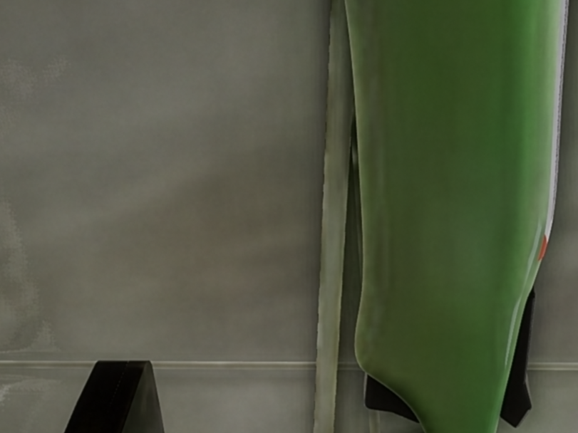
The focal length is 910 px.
1. How far is the wooden skewer laterally from where the fingertips are in millimetres? Just the number. Count right as positive.
-15
2. Is the point at [130, 33] within 23 mm of the gripper's line of approach?
no
3. Under 100 mm from my fingertips to the green lighter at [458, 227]?
yes
